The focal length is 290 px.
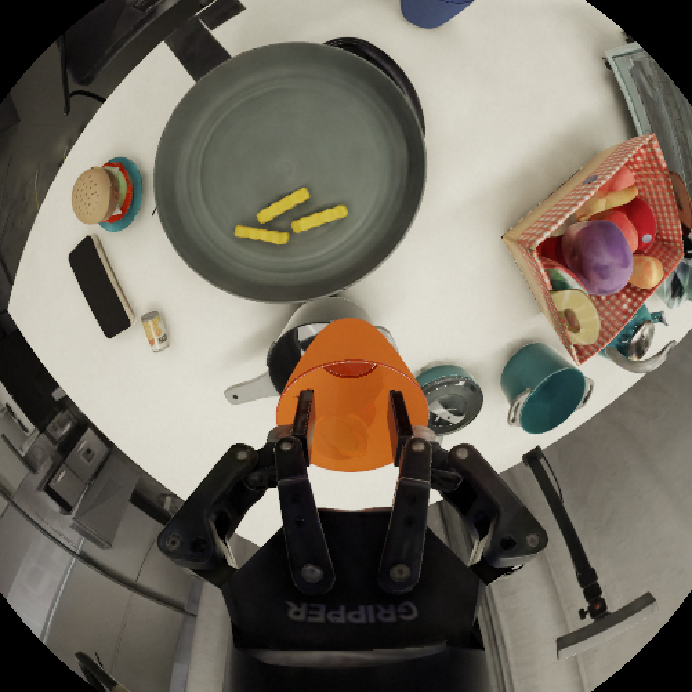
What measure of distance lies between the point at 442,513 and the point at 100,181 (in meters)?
1.219

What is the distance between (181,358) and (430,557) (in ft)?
1.311

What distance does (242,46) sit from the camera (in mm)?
183

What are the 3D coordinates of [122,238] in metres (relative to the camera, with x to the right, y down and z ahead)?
(-0.292, -0.142, 0.284)

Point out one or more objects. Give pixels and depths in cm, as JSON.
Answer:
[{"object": "grey round pan", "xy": [258, 127], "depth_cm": 21.0}, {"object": "black smartphone", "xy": [105, 304], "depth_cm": 31.0}, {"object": "toy hamburger", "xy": [97, 187], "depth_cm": 19.5}, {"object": "teal pot", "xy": [528, 377], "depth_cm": 32.0}, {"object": "purple toy vegetable", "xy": [584, 253], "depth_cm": 21.5}]

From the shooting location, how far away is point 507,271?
0.315 metres

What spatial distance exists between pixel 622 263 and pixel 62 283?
738 mm

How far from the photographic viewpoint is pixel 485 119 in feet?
0.748

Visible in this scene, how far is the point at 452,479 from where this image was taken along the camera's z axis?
0.109 meters

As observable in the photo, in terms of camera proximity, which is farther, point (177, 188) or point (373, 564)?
point (177, 188)

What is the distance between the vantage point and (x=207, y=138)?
0.691 feet

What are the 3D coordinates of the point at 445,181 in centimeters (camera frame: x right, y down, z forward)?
(10.7, -17.8, 26.8)

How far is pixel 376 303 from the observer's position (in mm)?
337

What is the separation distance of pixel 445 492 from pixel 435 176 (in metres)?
0.295

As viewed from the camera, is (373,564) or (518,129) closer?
(373,564)

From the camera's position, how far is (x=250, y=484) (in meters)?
0.111

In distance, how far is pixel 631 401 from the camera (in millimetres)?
718

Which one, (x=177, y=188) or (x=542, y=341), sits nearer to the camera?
(x=177, y=188)
